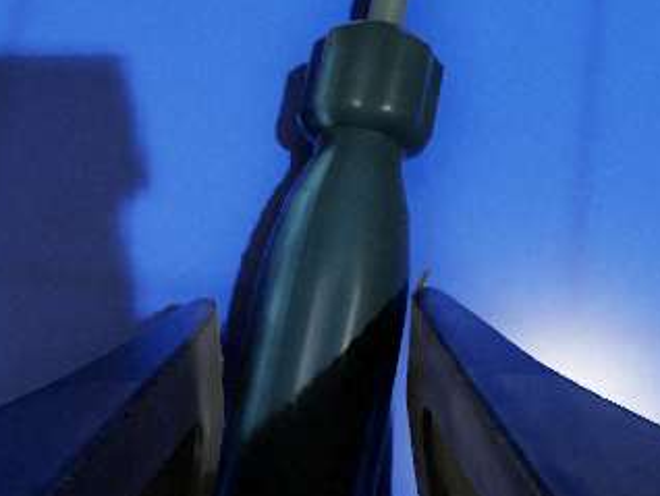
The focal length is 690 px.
Question: What's the distance from my viewpoint to pixel x=287, y=345? No need to be exact. Reply in plain English.
Answer: I'd estimate 9 cm.

Question: how far apart pixel x=275, y=268 and pixel x=438, y=73
No need to be exact. Reply in plain English.
Answer: Straight line: 4 cm.

Question: In terms of distance from the camera, does pixel x=575, y=30 exceed pixel x=333, y=57? Yes or no?
Answer: yes

Question: How far off is pixel x=438, y=73 from whoever took this picture? No need to be exact. Reply in plain English.
Answer: Its depth is about 11 cm.

